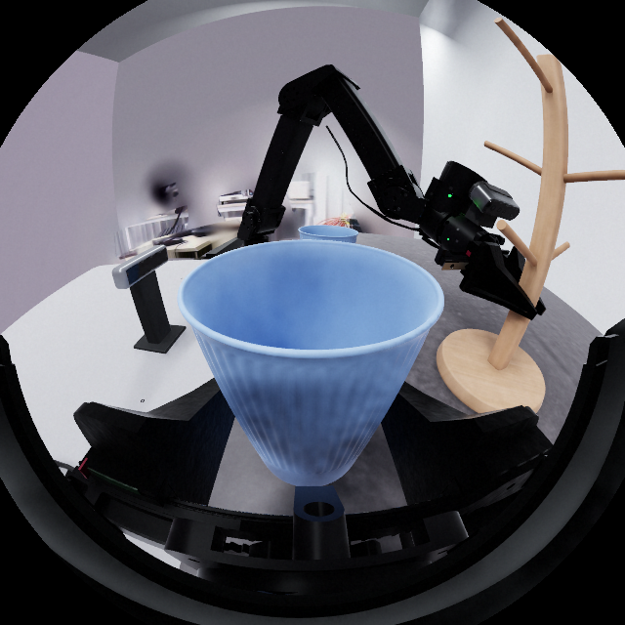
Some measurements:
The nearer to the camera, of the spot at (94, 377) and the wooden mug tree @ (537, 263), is the wooden mug tree @ (537, 263).
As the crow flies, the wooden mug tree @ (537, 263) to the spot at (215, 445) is 11 inches.
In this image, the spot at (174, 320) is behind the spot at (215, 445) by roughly 10 inches.
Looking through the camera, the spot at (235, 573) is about 1 inch away.
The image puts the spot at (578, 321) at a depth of 13 inches.
